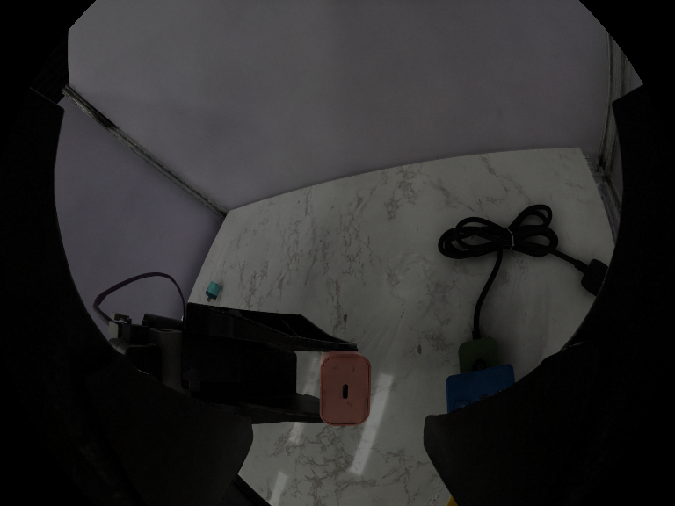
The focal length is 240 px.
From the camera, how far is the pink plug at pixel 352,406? around 4.4 inches
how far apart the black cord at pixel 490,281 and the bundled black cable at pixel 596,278 around 5.5 inches
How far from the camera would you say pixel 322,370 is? around 4.6 inches
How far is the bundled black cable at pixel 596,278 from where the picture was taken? around 6.1 inches
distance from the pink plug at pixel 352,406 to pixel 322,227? around 16.5 inches
